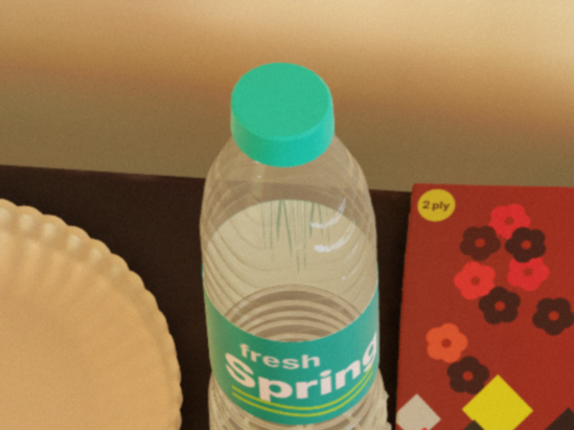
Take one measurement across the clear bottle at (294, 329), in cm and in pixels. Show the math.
Physical size ≈ 5.7 cm
Endpoints: (208, 334), (379, 325)
Apparent size = √((379 − 208)² + (334 − 325)²) = 171 px
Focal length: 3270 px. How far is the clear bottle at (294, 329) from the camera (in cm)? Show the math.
Distance from the camera = focal length × physical size ÷ apparent size = 3270 × 5.7 ÷ 171 = 109.0 cm
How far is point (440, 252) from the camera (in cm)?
120.2
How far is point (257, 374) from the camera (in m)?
1.073
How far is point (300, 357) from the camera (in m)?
1.060
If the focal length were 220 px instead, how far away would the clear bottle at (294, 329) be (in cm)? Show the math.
Distance from the camera = focal length × physical size ÷ apparent size = 220 × 5.7 ÷ 171 = 7.3 cm
